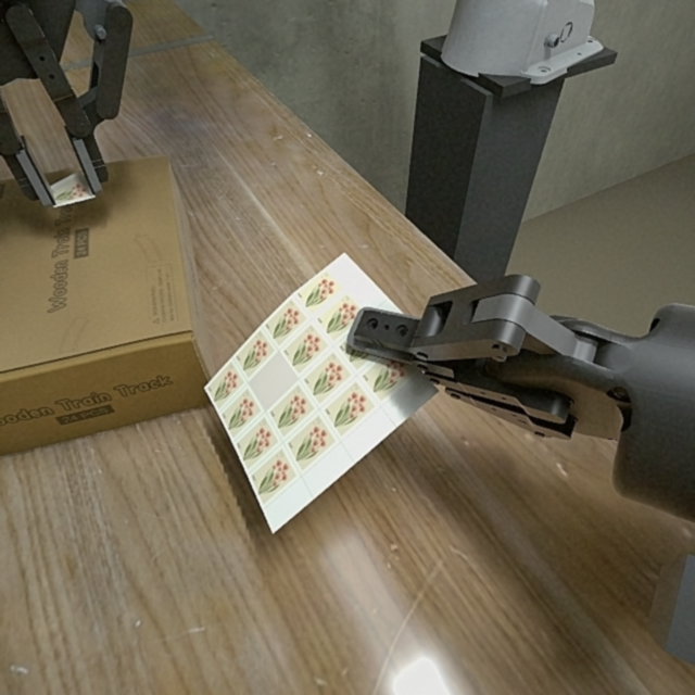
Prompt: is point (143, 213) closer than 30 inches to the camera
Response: Yep

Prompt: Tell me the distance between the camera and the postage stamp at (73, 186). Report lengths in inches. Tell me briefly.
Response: Around 13.0 inches.

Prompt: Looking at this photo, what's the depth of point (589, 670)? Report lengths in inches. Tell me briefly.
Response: 9.7 inches or so.

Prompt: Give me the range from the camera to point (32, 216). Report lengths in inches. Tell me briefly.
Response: Maybe 14.2 inches.

